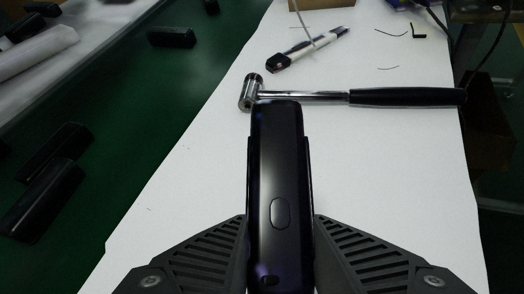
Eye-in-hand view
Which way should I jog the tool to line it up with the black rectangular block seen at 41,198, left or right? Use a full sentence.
Relative to my fingers, the black rectangular block seen at 41,198 is on my left.
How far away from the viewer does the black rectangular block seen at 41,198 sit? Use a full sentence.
In this image, the depth of the black rectangular block seen at 41,198 is roughly 0.283 meters.
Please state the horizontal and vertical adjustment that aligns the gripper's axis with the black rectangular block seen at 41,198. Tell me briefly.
You'd move 0.249 meters left and 0.027 meters down.
